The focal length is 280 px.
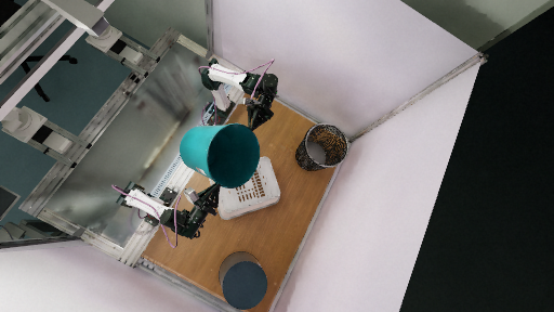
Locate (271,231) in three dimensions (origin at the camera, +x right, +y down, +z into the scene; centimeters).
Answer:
(-3.3, 41.6, 155.0)

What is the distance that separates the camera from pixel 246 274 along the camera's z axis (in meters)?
1.207

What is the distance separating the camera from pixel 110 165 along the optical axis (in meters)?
1.467

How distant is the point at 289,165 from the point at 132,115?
92.1cm

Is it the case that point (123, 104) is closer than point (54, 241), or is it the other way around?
point (54, 241)

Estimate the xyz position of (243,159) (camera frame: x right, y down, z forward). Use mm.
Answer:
(-140, 16, 1191)

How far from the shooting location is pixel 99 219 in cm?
139.9

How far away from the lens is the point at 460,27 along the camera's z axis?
3.376ft

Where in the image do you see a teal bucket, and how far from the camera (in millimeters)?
(223, 159), 1267 millimeters

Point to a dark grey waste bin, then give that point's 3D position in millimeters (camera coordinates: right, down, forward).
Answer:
[246,276], at (-133, 519, 1205)

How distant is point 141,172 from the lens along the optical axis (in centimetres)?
148.8

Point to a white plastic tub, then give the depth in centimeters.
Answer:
(227,200), 139.6 centimeters

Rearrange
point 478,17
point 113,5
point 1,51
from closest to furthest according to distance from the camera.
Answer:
point 1,51
point 478,17
point 113,5

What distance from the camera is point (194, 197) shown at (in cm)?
93.5

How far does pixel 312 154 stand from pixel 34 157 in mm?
2047

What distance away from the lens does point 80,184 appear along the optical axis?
141.8cm

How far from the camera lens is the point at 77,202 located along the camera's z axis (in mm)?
1397

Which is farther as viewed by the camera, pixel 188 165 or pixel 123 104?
pixel 123 104

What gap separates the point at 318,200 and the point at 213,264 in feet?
2.211

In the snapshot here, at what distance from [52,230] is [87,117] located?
3.191 feet
